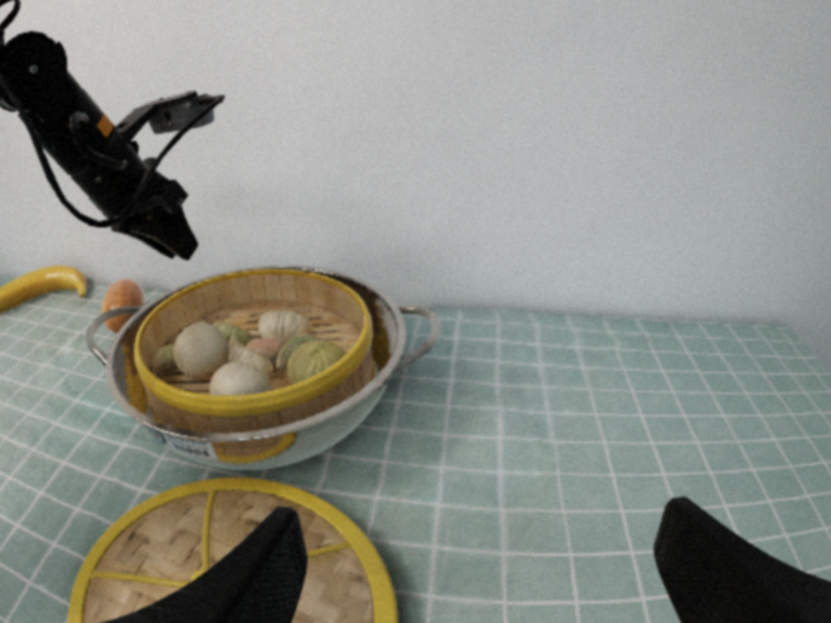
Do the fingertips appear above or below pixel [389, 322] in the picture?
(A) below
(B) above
A
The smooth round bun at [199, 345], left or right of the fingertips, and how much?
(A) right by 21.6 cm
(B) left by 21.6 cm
B
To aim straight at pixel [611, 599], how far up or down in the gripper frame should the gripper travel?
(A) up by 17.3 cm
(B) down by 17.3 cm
B
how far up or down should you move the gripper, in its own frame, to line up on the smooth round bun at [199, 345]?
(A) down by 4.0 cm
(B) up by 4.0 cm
A
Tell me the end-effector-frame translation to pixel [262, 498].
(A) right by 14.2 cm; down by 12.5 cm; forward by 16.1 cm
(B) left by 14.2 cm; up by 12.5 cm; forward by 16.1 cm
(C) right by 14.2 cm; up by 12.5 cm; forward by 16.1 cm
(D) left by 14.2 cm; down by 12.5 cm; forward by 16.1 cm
D
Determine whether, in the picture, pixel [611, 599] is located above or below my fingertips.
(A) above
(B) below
B
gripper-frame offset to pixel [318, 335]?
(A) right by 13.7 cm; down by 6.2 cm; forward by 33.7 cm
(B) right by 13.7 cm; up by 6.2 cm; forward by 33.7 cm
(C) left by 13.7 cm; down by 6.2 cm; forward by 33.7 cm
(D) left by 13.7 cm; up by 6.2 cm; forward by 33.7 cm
C
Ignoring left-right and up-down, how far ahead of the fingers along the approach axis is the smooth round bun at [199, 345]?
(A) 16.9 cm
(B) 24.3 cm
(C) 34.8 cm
B
